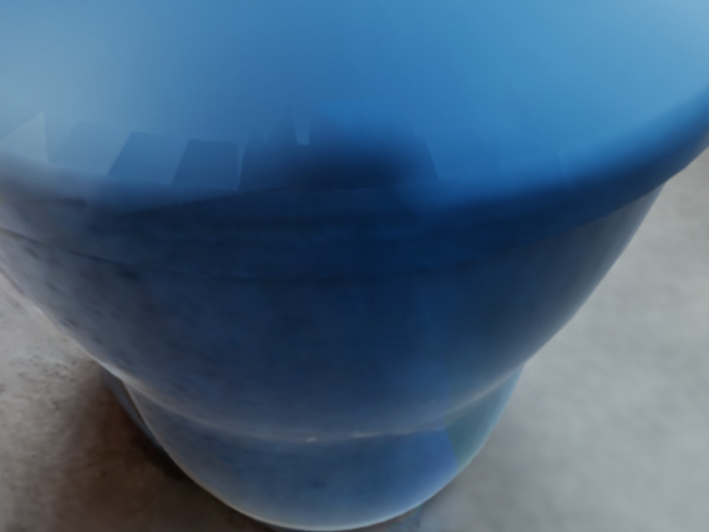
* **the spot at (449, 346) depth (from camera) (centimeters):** 55.1
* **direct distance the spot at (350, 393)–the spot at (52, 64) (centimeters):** 32.2
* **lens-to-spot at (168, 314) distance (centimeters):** 49.8
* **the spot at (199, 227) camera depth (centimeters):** 38.8
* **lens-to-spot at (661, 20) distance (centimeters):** 47.8
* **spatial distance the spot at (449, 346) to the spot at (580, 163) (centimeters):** 19.1
